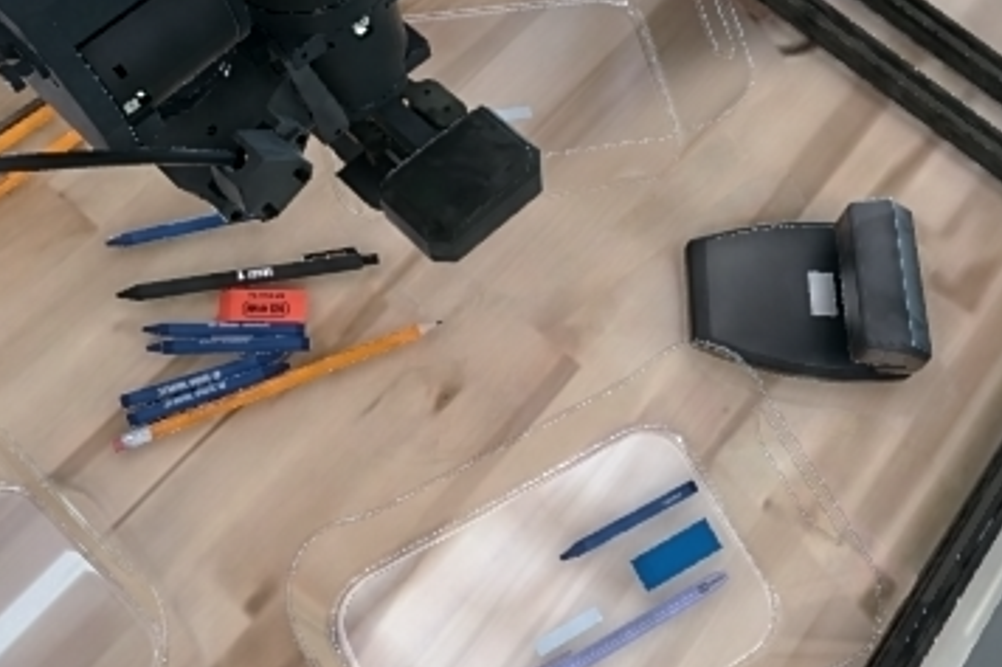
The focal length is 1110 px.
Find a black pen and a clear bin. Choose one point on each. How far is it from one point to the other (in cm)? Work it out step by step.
Black pen: pixel (240, 280), depth ≈ 63.2 cm
Clear bin: pixel (387, 659), depth ≈ 57.2 cm
Gap across the image ≈ 21.6 cm
Depth gap = 63.2 − 57.2 = 6.0 cm
Distance = √(gap across the image² + depth gap²) = √(21.6² + 6.0²) = 22.4 cm
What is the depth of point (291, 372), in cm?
61.8
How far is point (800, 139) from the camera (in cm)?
74.5
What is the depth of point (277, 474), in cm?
60.2
